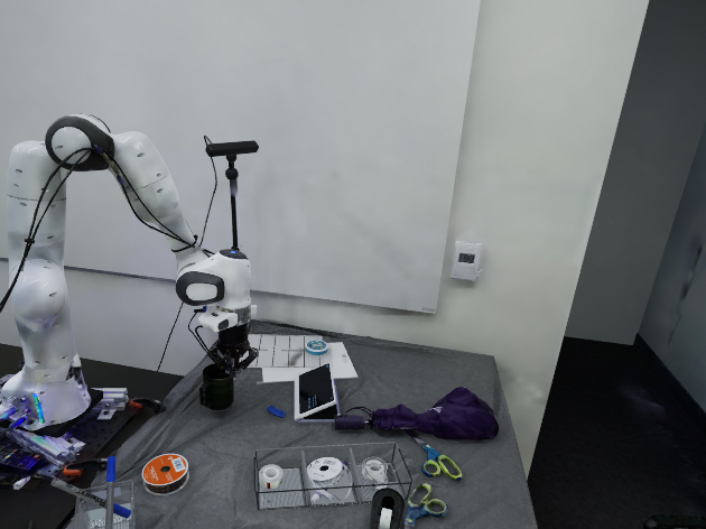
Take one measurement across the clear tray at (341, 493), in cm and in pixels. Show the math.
Actual span ≈ 13.6 cm
Edge pixels: (330, 444), (334, 505)
Apparent span = sqrt((334 - 330)^2 + (505 - 444)^2) = 61 px
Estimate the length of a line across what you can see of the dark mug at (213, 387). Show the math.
Actual span ≈ 8.9 cm
Edge pixels: (200, 387), (233, 387)
Apparent span = 233 - 200 = 33 px
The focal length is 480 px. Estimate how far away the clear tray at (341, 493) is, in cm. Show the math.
Depth = focal length * actual span / apparent span = 480 * 13.6 / 61 = 107.0 cm
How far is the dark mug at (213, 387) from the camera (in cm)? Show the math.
Depth = focal length * actual span / apparent span = 480 * 8.9 / 33 = 129.5 cm
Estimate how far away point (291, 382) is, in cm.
144.2
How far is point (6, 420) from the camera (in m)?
1.131
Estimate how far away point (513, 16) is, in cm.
128.6
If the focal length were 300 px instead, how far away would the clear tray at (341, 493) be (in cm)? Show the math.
Depth = focal length * actual span / apparent span = 300 * 13.6 / 61 = 66.9 cm
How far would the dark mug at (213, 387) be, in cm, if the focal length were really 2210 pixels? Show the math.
Depth = focal length * actual span / apparent span = 2210 * 8.9 / 33 = 596.0 cm
